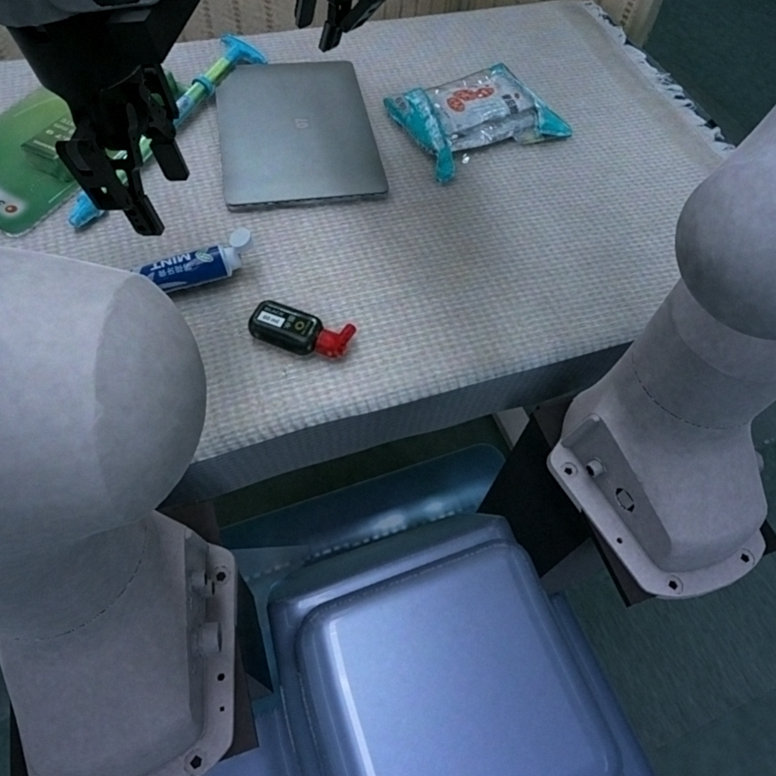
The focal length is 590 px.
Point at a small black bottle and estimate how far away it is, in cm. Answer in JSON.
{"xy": [294, 340], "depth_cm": 61.7}
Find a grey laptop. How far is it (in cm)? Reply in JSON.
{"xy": [270, 144], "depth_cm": 80.0}
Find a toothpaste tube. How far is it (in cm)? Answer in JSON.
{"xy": [186, 263], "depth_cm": 64.9}
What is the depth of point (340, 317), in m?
0.671
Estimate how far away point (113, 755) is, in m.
0.384
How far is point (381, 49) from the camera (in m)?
0.972
